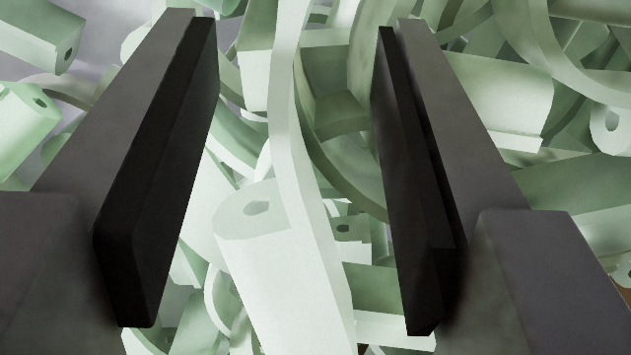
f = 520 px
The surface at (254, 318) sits 9.5 centimetres from the camera.
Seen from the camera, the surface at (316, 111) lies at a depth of 11.1 centimetres.
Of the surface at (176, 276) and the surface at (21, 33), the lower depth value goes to the surface at (21, 33).
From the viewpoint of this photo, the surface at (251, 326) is 19.1 centimetres away.
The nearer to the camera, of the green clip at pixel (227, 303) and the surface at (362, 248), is the surface at (362, 248).
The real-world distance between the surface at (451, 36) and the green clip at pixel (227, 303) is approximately 14.7 centimetres.
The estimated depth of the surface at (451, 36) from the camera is 11.5 centimetres.
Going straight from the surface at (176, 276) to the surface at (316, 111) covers 13.8 centimetres.
